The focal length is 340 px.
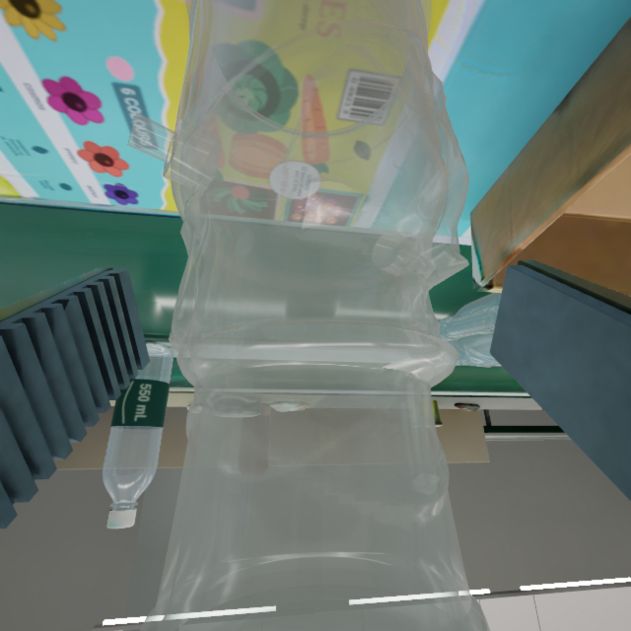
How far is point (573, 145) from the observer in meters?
0.136

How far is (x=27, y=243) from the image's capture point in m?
0.281

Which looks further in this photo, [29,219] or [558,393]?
[29,219]

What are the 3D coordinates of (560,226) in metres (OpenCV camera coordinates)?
(0.155, -0.056, 0.218)

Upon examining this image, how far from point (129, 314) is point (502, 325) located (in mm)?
85

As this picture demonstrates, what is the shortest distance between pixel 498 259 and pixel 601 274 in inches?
3.40

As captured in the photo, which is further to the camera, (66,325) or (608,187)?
(608,187)

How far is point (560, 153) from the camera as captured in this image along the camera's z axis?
0.471ft

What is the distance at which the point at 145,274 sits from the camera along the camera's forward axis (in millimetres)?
332

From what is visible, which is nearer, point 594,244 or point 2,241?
point 594,244

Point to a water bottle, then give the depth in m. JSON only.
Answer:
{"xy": [146, 408], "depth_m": 0.457}

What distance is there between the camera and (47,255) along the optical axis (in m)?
0.299

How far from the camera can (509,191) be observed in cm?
17.9

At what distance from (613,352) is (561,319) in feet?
0.038

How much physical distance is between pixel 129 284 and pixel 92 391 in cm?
2.5

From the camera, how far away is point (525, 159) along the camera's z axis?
6.72 inches

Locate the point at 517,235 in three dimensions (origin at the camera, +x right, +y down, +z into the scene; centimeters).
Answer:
(9.5, -3.8, 16.3)

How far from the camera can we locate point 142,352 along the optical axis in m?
0.083
